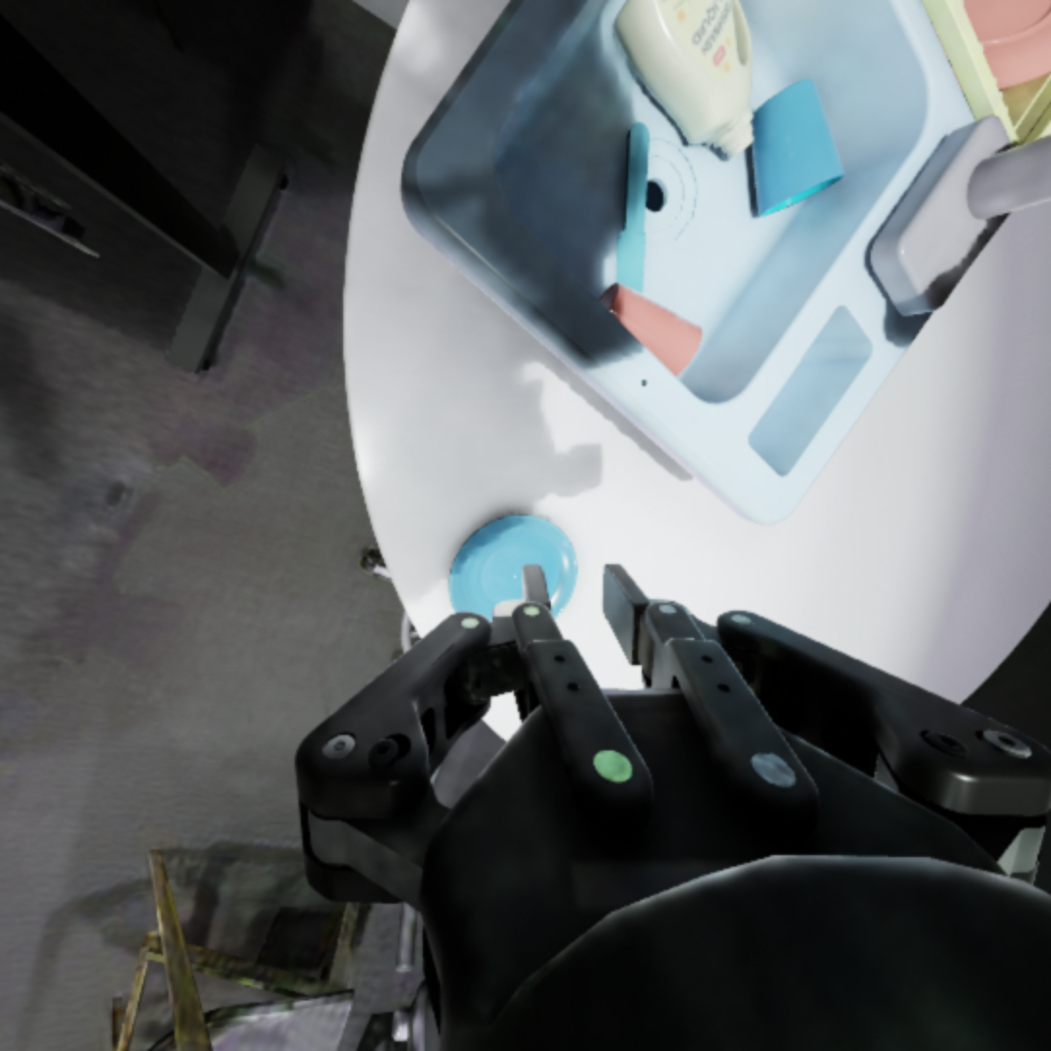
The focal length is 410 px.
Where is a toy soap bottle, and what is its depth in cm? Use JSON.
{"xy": [697, 6], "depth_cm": 19.8}
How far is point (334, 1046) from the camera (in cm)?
118.1
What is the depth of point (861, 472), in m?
0.382
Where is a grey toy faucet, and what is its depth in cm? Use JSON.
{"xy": [914, 241], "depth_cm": 19.8}
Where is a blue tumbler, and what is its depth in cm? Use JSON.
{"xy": [788, 159], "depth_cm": 22.6}
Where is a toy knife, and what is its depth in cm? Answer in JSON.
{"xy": [631, 249], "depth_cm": 23.8}
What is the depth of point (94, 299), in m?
1.026
